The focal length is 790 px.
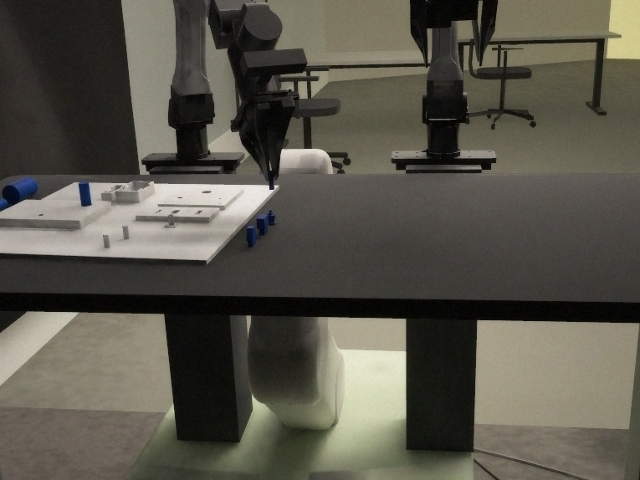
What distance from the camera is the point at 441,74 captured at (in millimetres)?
1454

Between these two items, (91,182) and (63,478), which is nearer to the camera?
(91,182)

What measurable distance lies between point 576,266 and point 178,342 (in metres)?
0.944

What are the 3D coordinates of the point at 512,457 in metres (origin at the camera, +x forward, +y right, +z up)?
(2.195, 0.535, -0.603)

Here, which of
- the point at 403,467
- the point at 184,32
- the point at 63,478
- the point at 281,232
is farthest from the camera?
the point at 63,478

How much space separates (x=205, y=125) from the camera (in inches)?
62.40

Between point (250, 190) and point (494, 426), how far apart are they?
4.490ft

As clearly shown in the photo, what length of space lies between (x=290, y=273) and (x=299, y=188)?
0.418 meters

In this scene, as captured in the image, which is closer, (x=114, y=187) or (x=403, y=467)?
(x=114, y=187)

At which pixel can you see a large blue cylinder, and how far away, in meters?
[24,187], 1.343 meters

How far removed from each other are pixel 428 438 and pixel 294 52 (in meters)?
0.907

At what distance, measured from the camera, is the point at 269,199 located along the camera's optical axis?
51.38 inches

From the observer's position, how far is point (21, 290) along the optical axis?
948 mm

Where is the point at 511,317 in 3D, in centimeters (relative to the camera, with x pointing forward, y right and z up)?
(87.5, 21.2, -8.6)

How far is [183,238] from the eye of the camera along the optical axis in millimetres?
1097

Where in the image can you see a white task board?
[44,229]

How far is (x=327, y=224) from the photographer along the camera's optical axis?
116.0 cm

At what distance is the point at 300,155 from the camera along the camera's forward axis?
1.556 m

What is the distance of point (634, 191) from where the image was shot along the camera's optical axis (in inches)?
50.21
